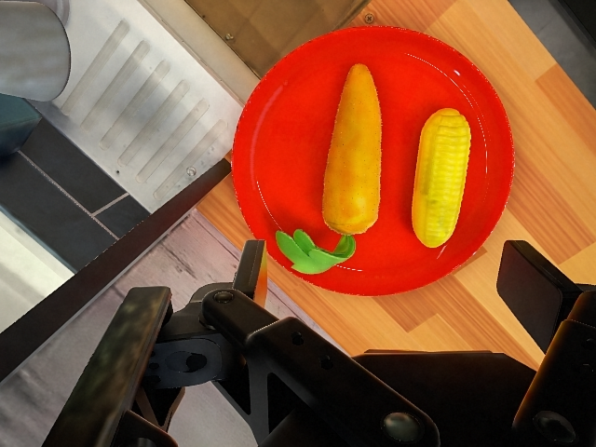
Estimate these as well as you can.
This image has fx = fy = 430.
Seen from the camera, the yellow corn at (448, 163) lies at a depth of 10 inches.
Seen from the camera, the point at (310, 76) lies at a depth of 11 inches.
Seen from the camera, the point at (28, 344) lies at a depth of 5 inches.
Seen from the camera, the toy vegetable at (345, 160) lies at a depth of 10 inches.
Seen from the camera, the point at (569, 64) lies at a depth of 30 inches.
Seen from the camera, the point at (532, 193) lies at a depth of 11 inches.
